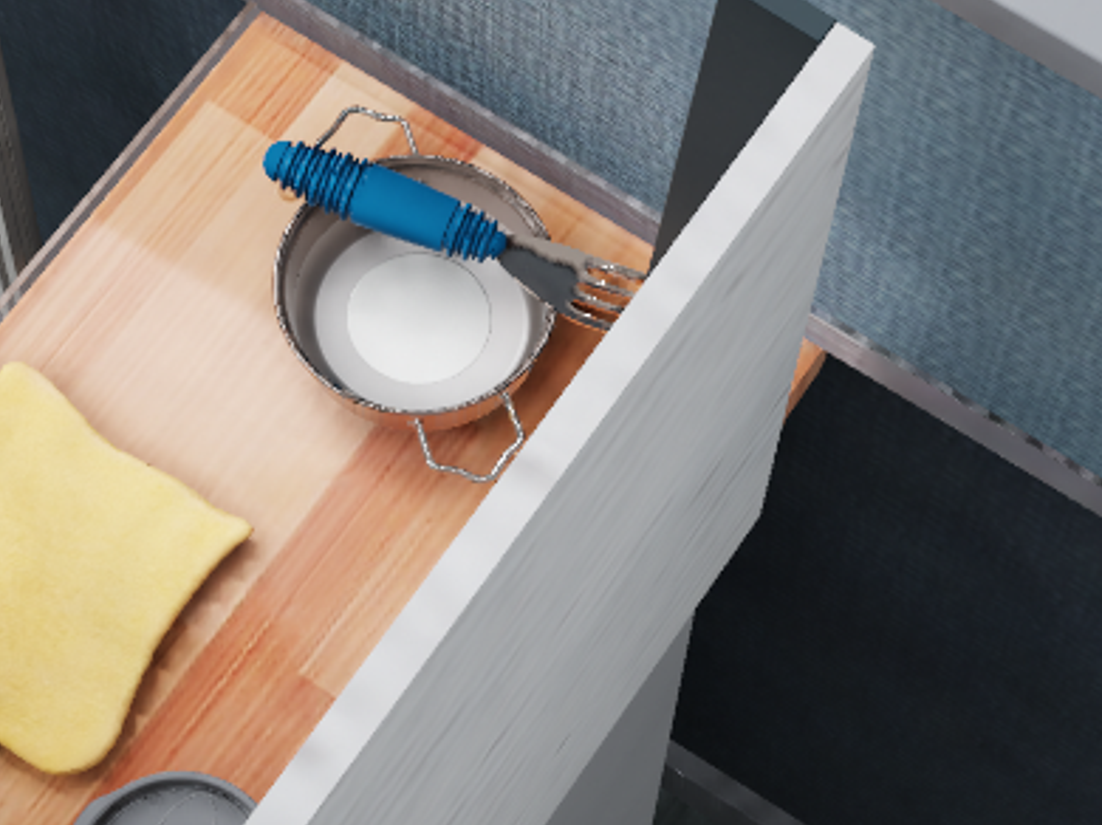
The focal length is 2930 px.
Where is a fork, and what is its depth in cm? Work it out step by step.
Location: (405, 218)
Opposite edges: (262, 156), (585, 288)
Apparent span = sqrt((585 - 262)**2 + (288 - 156)**2) = 349 px
Actual span ~ 12.4 cm
Distance from the camera = focal length * actual span / apparent span = 2930 * 12.4 / 349 = 104.1 cm
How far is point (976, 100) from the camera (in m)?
0.87
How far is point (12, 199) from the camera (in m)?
1.38
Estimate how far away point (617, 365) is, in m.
0.71
